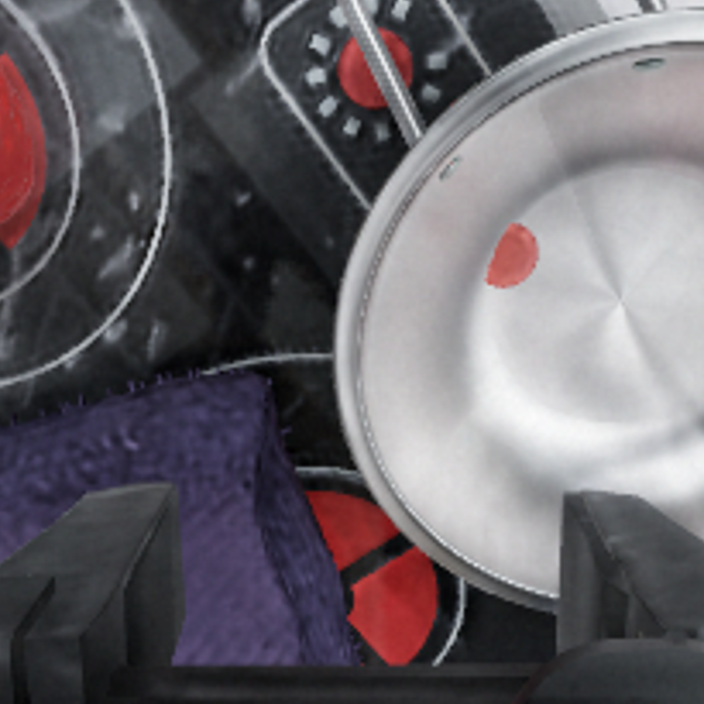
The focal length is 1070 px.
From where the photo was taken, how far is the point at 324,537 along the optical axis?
0.21 meters

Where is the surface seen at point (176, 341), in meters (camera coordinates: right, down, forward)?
(-0.031, -0.001, 0.194)

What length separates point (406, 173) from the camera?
0.501ft

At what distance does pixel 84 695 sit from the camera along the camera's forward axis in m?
0.10

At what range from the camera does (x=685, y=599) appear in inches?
4.17

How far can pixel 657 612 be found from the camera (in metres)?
0.10

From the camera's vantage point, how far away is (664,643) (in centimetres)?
9.2

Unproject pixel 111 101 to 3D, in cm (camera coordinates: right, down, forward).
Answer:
(-3.9, -4.0, 17.9)

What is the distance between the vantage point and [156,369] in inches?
7.74

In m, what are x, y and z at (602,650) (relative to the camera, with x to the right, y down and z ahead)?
(0.022, 0.026, 0.091)

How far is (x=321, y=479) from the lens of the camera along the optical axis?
20.4cm

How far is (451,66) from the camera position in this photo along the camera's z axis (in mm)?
176
